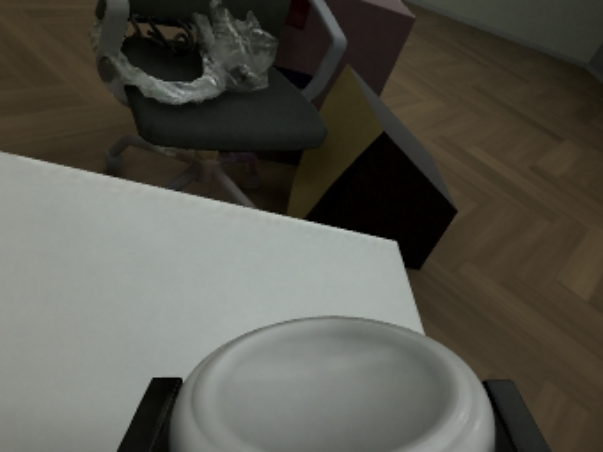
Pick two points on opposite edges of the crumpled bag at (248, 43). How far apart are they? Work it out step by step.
Actual span ≈ 15.6 cm
Opposite edges: (216, 48), (278, 39)
Span in the image = sqrt((278 - 216)^2 + (48 - 39)^2) = 63 px
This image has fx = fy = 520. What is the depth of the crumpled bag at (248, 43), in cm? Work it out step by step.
Depth = focal length * actual span / span in the image = 520 * 15.6 / 63 = 128.8 cm
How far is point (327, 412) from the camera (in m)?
0.107
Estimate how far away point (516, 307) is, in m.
1.810
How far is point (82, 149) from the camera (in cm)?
162.7
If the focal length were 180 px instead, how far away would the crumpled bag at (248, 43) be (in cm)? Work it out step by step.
Depth = focal length * actual span / span in the image = 180 * 15.6 / 63 = 44.6 cm
